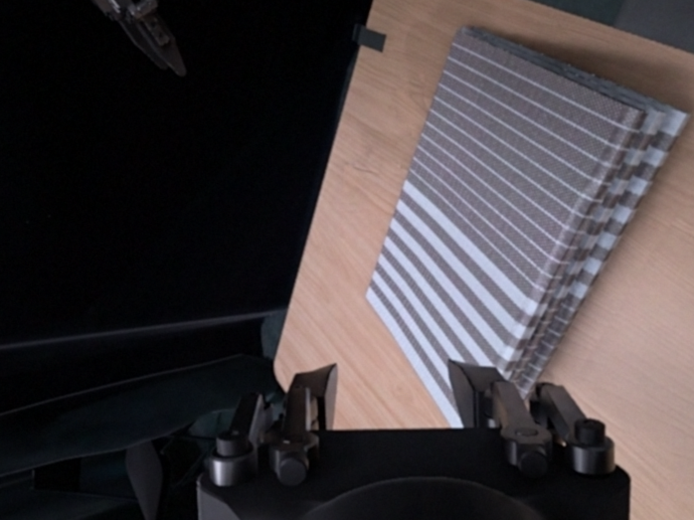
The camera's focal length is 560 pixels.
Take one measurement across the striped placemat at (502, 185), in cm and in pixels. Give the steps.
Actual size ≈ 30.1 cm
Edges: (420, 378), (553, 70)
Apparent size = √((553 - 420)² + (378 - 70)²) = 335 px
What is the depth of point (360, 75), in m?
0.646
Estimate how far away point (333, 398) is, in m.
0.209
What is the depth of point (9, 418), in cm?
151.1
